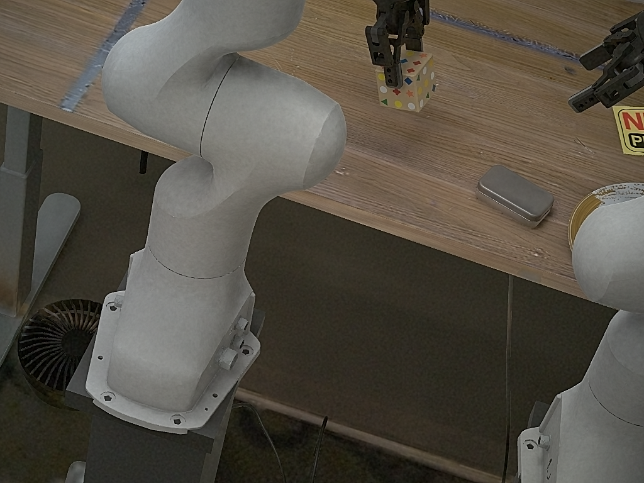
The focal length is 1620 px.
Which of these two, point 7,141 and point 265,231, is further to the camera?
point 265,231

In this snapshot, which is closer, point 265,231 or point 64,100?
point 64,100

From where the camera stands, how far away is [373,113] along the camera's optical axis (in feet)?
7.314

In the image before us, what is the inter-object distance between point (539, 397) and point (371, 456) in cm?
38.3

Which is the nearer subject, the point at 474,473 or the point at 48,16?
the point at 48,16

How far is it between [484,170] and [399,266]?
1.105 m

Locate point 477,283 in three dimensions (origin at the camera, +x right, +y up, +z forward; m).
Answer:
(0.315, -0.086, 3.288)

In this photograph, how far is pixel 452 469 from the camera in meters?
2.935

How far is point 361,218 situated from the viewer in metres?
2.098

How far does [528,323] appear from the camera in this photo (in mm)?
3235

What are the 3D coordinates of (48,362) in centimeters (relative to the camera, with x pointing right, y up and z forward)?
(-47.7, -21.1, 283.3)

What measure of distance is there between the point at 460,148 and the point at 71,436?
3.262 feet

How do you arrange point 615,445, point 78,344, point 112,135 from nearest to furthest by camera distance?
point 615,445
point 112,135
point 78,344

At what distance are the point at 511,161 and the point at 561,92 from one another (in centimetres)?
19.0

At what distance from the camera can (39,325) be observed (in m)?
2.920

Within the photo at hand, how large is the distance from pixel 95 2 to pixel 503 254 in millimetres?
687

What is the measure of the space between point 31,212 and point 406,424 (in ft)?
2.580

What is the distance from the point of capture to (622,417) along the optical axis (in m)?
1.696

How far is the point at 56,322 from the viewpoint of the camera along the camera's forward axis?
2.884m

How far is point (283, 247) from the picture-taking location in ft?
10.685

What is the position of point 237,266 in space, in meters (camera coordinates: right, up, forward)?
(-0.091, -0.027, 1.745)

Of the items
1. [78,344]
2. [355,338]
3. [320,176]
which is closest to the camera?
[320,176]

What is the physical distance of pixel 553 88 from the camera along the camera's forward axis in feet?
7.699
